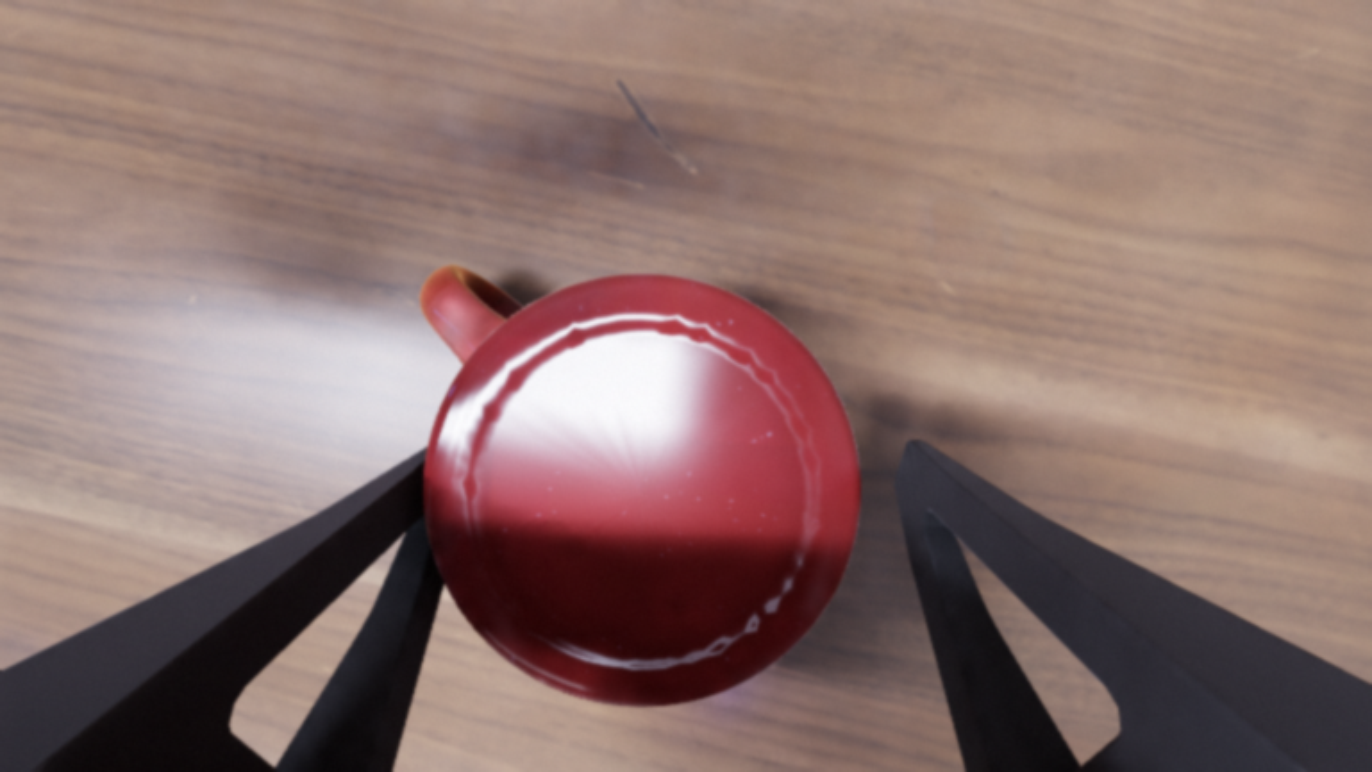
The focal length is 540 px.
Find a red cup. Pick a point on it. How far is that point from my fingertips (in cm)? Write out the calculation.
Where the fingertips would meet: pixel (680, 461), depth ≈ 11.9 cm
Red cup: pixel (706, 504), depth ≈ 10.1 cm
Forward = object depth - fingertip depth = 10.1 - 11.9 = -1.8 cm
Right of the fingertips ≈ 0.5 cm
Down from the fingertips ≈ 0.6 cm
Total distance = sqrt(forward^2 + right^2 + down^2) = sqrt((-1.8)^2 + 0.5^2 + 0.6^2) = 2.0 cm
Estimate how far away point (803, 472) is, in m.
0.100
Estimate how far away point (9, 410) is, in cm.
17.6
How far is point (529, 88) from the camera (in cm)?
17.3
